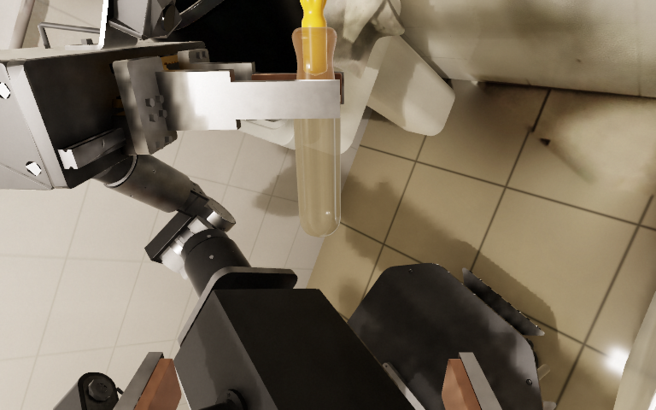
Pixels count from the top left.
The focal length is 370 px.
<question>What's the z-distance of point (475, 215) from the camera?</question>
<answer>127.6 cm.</answer>
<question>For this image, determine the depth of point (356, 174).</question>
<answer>165.0 cm.</answer>
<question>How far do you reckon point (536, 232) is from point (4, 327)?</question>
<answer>152.4 cm.</answer>
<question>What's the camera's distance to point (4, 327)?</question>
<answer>94.7 cm.</answer>
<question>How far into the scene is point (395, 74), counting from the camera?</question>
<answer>111.4 cm.</answer>
